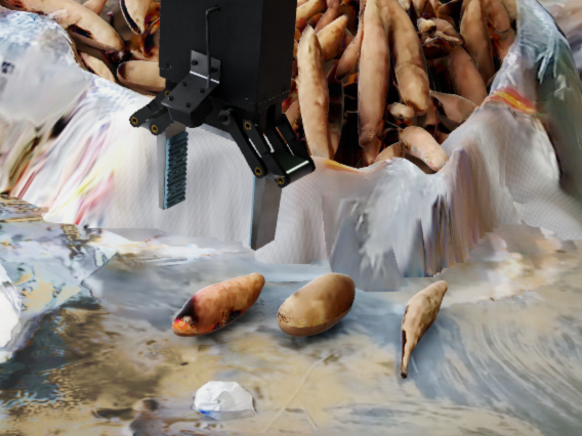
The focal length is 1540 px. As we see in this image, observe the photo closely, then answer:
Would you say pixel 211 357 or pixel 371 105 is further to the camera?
pixel 371 105

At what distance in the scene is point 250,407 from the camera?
112.0 cm

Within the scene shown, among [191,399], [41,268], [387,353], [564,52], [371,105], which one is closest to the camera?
[191,399]

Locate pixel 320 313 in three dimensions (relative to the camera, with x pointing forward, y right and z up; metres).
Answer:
(1.196, 0.023, -0.074)

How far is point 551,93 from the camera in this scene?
1.458 m

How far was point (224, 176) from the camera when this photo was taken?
1.324 meters

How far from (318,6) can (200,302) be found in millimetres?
391

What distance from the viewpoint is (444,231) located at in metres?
1.317

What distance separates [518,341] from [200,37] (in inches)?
14.32

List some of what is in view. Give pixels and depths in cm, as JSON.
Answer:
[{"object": "sweet potato", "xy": [312, 62], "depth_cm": 137.7}]

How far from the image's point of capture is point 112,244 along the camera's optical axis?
1328 millimetres

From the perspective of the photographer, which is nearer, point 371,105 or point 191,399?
point 191,399

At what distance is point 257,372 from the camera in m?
1.168

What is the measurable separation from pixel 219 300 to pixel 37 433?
0.191 m

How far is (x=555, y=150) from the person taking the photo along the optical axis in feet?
4.727

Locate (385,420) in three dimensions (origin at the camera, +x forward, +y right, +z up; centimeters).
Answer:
(112.4, 6.9, -14.8)

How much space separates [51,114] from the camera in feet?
4.464

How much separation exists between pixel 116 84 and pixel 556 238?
419mm
